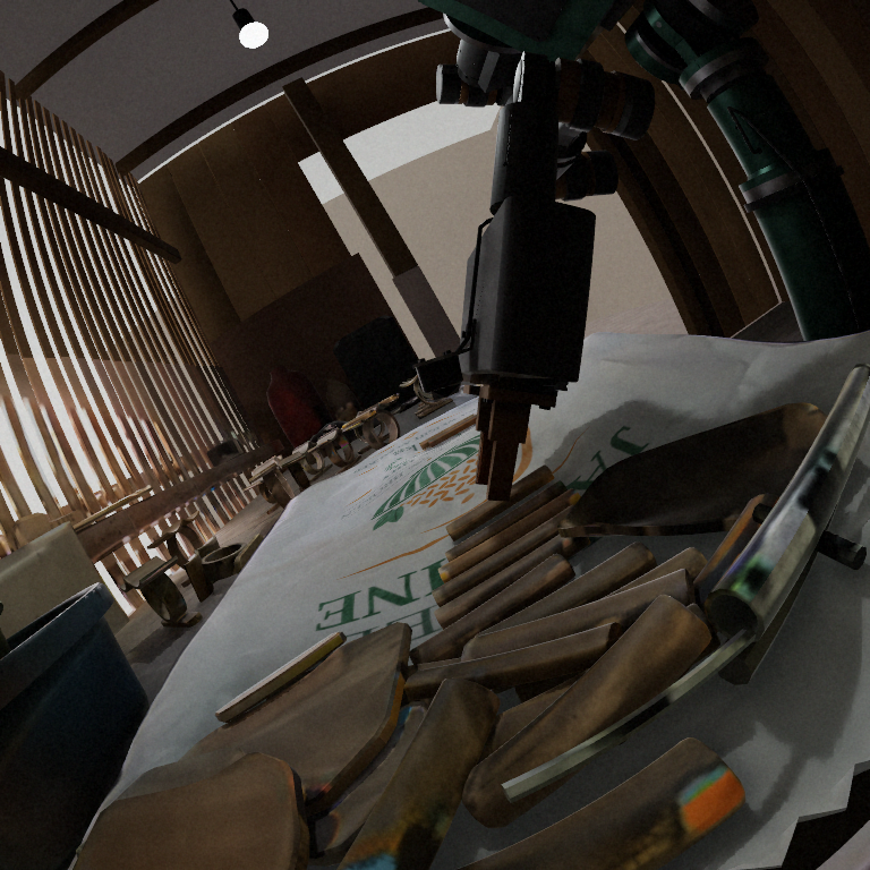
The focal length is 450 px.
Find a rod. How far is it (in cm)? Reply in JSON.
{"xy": [540, 480], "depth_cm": 27.1}
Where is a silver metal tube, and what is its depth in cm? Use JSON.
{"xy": [741, 611], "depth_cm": 7.7}
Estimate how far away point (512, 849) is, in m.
0.062
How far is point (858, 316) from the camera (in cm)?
31.7
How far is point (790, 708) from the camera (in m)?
0.062
